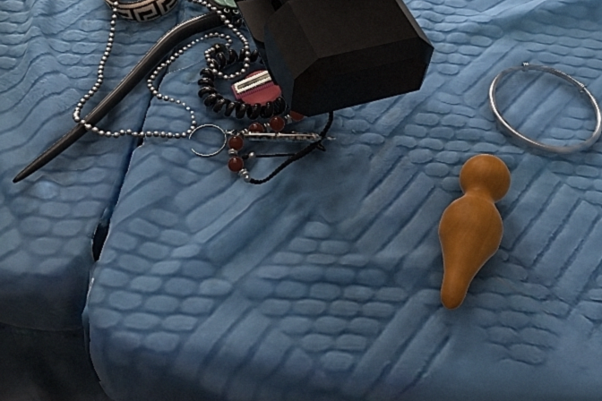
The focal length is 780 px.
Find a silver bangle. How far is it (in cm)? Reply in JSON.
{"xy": [589, 141], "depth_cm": 43.8}
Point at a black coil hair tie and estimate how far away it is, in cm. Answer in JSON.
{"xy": [269, 113], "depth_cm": 41.7}
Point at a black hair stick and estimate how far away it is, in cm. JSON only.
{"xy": [172, 38], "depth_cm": 44.4}
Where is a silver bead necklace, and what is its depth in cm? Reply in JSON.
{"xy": [215, 51], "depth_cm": 44.5}
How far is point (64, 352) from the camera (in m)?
0.446
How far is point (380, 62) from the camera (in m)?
0.305
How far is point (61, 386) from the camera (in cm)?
46.2
